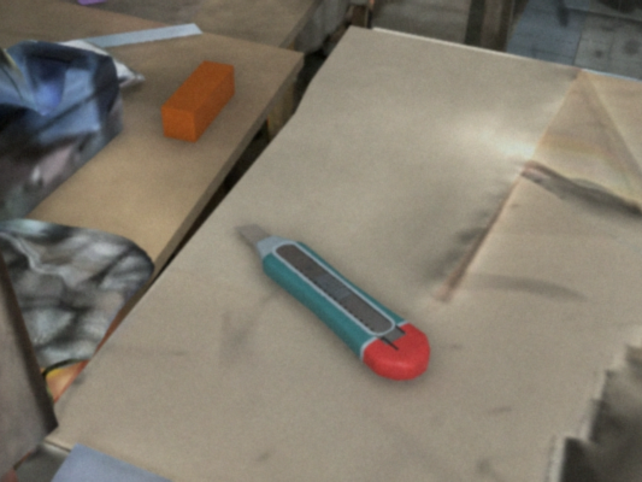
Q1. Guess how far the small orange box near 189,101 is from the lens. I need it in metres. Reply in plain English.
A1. Relative to the camera, the small orange box near 189,101 sits at a depth of 0.647 m.

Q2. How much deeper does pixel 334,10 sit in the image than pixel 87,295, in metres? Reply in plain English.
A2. Pixel 334,10 is more remote from the camera than pixel 87,295 by 0.985 m.

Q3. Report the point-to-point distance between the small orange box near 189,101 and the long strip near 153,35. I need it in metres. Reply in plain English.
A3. Measured in 3D, the distance from the small orange box near 189,101 to the long strip near 153,35 is 0.198 m.

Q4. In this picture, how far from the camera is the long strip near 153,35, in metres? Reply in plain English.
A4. The long strip near 153,35 is at a depth of 0.805 m.

